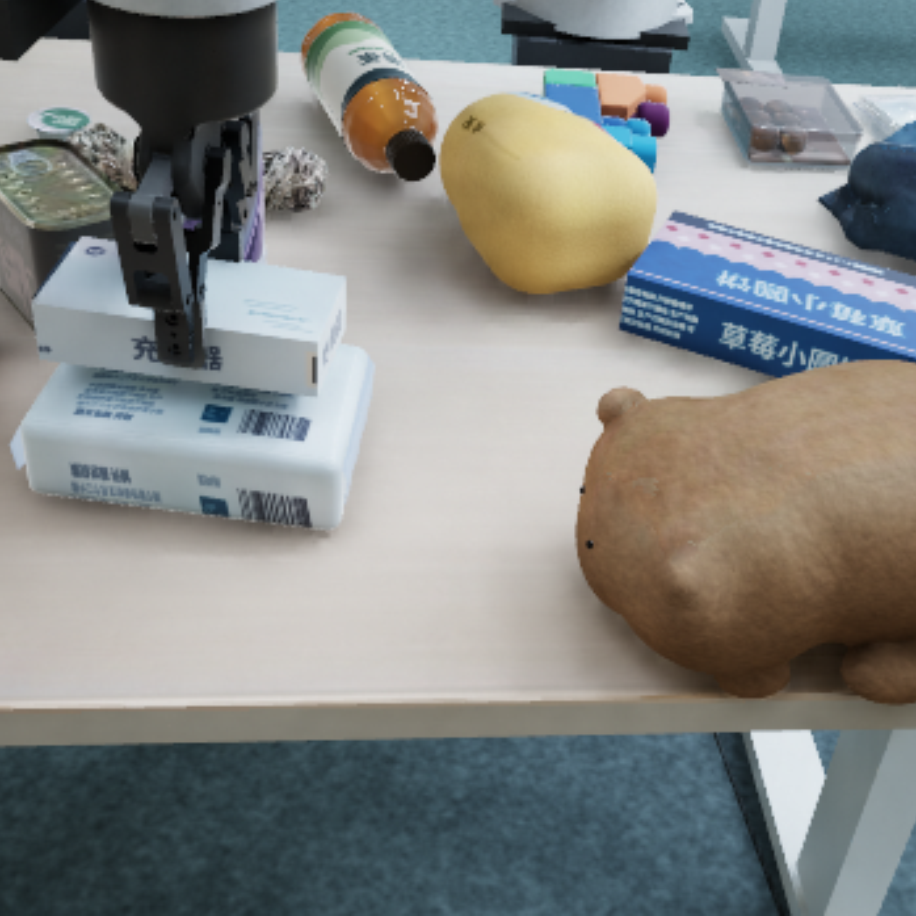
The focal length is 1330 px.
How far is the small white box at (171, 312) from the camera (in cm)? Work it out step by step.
Physical size ≈ 13.9 cm
Edges: (34, 294), (340, 336)
Size in pixels = √((340 − 34)² + (336 − 294)²) = 309 px
Depth = focal length × physical size ÷ size in pixels = 1330 × 13.9 ÷ 309 = 59.8 cm
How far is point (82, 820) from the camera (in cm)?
134.1
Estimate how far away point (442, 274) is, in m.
0.845
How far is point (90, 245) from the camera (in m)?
0.649
